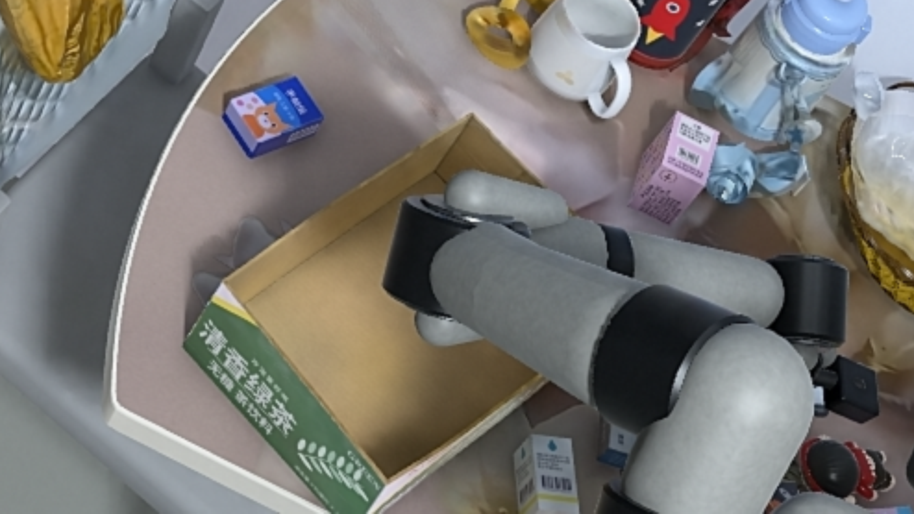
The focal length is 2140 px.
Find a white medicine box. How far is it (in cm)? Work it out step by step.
Pixel: (541, 465)
Endpoints: (516, 474), (574, 474)
Apparent size = 574 - 516 = 58 px
Physical size: about 4.8 cm
Distance = focal length * physical size / apparent size = 2140 * 4.8 / 58 = 177.1 cm
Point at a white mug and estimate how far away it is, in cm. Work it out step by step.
Pixel: (567, 36)
Endpoints: (538, 19), (625, 60)
Apparent size = sqrt((625 - 538)^2 + (60 - 19)^2) = 96 px
Physical size: about 9.1 cm
Distance = focal length * physical size / apparent size = 2140 * 9.1 / 96 = 202.9 cm
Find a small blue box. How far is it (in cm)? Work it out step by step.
Pixel: (274, 115)
Endpoints: (231, 132), (314, 101)
Apparent size = sqrt((314 - 231)^2 + (132 - 101)^2) = 89 px
Physical size: about 7.7 cm
Distance = focal length * physical size / apparent size = 2140 * 7.7 / 89 = 185.1 cm
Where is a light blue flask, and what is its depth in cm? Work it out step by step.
Pixel: (776, 100)
Endpoints: (697, 75), (810, 115)
Apparent size = sqrt((810 - 697)^2 + (115 - 75)^2) = 120 px
Physical size: about 11.0 cm
Distance = focal length * physical size / apparent size = 2140 * 11.0 / 120 = 196.2 cm
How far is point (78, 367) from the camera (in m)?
1.98
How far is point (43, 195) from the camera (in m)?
2.08
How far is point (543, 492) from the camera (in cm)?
168.0
